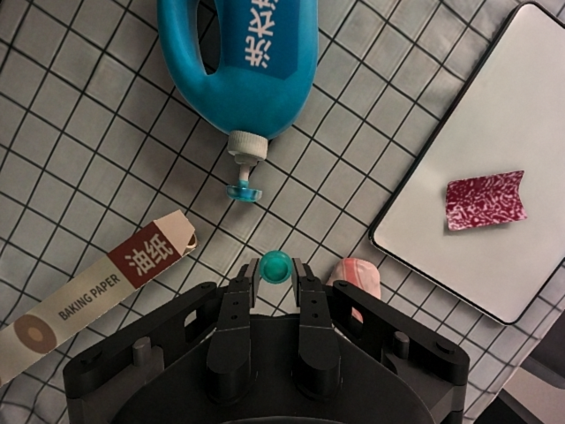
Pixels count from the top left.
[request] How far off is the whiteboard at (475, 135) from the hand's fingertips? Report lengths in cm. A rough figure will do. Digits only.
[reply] 26
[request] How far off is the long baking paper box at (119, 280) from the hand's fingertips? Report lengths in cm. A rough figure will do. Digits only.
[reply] 15
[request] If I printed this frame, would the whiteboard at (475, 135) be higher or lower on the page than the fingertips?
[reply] higher
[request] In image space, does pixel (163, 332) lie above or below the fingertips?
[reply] below
